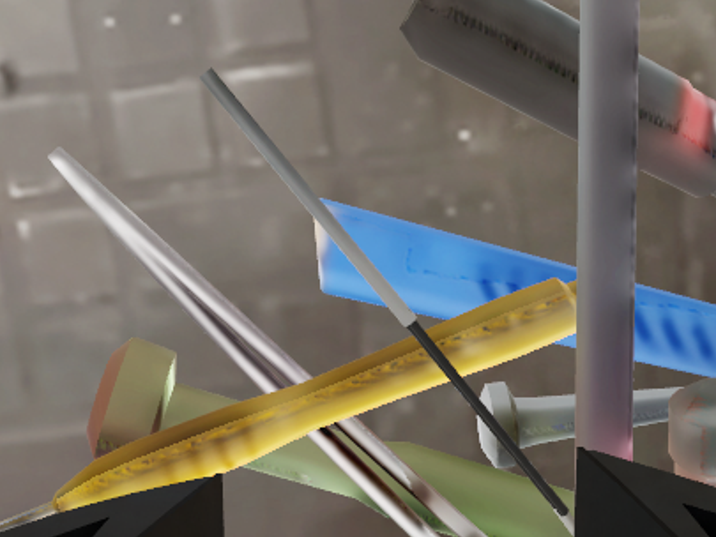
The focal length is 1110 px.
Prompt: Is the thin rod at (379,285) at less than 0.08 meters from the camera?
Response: Nope.

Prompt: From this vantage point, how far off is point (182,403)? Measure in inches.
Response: 7.1 inches.

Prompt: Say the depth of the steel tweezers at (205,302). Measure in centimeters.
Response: 17.8 centimeters.

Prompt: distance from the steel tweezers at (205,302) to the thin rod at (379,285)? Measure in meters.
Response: 0.031 meters.

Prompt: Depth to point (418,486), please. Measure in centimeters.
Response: 17.5 centimeters.

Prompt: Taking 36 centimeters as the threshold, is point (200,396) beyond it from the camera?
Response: Nope.

